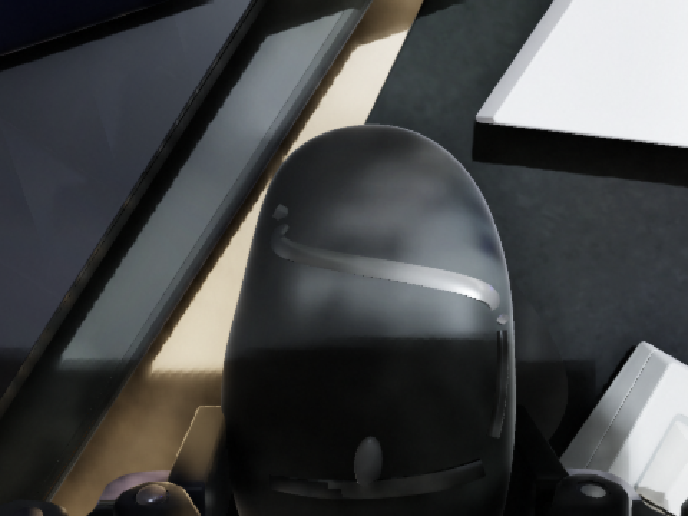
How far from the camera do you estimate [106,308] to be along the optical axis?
15.5 cm

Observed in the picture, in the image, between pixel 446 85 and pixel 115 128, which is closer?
pixel 115 128

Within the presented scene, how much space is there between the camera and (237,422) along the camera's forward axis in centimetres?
14.9

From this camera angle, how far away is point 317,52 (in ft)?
0.48

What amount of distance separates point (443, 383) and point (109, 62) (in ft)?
0.28

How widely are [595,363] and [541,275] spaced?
0.03m

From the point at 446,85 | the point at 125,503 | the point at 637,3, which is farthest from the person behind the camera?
the point at 446,85

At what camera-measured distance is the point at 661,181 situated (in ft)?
0.54

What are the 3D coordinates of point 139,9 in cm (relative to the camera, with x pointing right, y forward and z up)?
(-3.6, 12.5, 4.3)

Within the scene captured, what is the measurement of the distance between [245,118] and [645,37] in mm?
80

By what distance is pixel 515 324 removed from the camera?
0.547 feet

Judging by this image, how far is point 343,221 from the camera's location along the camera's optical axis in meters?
0.14

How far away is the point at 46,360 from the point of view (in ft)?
0.52

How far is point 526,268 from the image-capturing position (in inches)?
6.63

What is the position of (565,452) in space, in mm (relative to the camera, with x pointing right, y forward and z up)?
(53, 172, -46)

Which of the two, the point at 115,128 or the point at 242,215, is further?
the point at 242,215

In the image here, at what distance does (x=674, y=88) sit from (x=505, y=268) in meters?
0.05

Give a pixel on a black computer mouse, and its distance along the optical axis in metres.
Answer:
(353, 399), 0.134 metres
